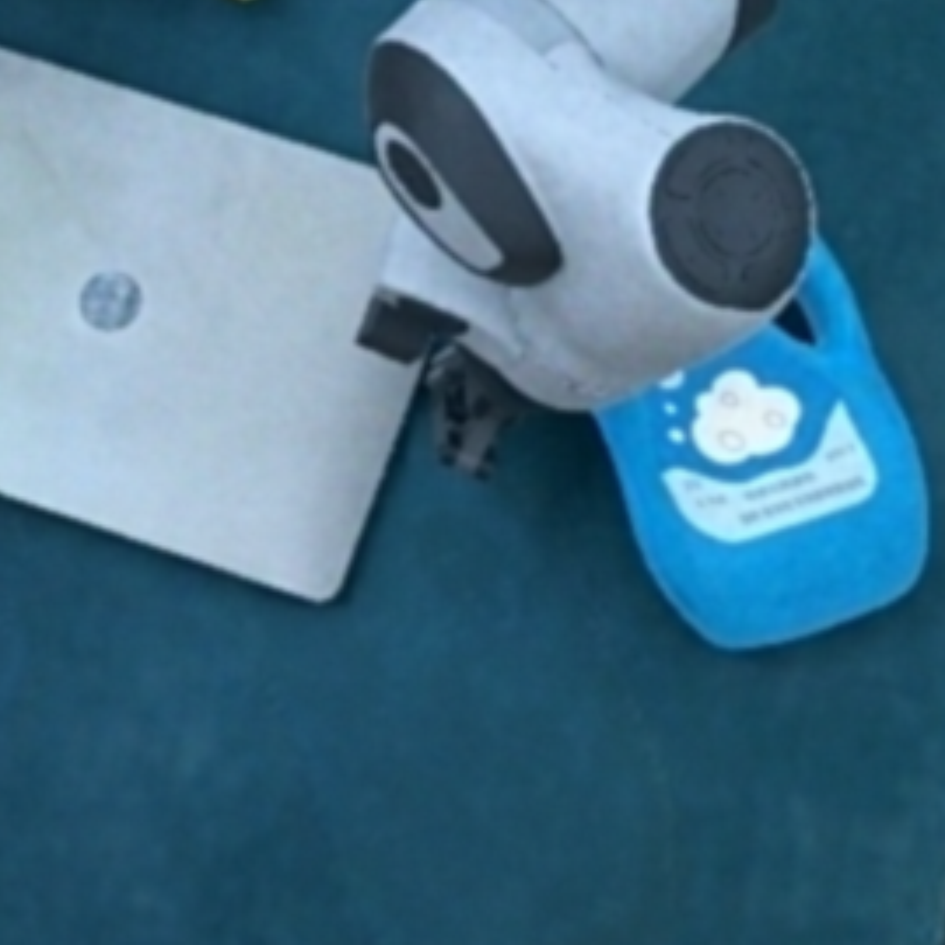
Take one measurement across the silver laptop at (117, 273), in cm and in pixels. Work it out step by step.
Physical span: about 21.1 cm
Endpoints: (37, 507), (175, 105)
Apparent span = sqrt((175 - 37)^2 + (507 - 105)^2) = 425 px
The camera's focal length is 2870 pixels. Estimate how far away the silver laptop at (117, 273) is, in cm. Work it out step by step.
Distance = focal length * physical span / apparent span = 2870 * 21.1 / 425 = 142.5 cm
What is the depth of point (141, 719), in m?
1.326
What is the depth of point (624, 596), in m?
1.340
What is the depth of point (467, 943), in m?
1.289
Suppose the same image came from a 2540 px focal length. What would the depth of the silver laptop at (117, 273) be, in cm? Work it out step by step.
Distance = focal length * physical span / apparent span = 2540 * 21.1 / 425 = 126.1 cm
